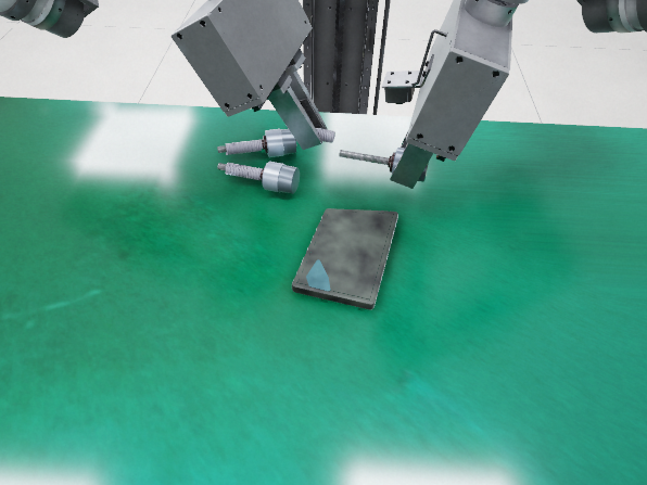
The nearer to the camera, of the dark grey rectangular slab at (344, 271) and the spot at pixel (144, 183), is the dark grey rectangular slab at (344, 271).
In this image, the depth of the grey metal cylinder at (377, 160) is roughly 20.2 inches.
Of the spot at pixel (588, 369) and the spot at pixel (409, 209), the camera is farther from the spot at pixel (409, 209).
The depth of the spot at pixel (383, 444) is 14.7 inches.
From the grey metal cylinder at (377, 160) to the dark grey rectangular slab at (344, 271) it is 5.0 inches.
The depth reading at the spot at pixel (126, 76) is 83.4 inches.
